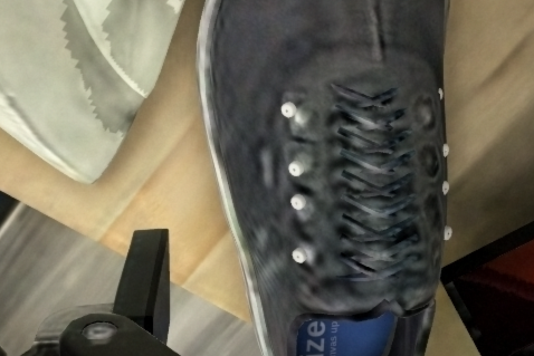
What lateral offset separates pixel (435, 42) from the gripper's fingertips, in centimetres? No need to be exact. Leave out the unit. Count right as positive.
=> +3
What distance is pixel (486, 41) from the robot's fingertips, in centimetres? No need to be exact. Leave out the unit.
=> 15
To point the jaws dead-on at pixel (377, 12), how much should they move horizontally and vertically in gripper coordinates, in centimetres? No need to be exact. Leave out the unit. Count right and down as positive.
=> +1, -4
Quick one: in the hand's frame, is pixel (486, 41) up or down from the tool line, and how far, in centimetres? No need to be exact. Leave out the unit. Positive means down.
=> -2
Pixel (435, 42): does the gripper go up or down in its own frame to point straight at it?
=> up
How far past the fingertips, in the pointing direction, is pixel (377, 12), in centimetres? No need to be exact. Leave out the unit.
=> 8
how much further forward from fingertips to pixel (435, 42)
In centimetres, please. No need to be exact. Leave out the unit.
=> 9
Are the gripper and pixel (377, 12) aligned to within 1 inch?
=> nope
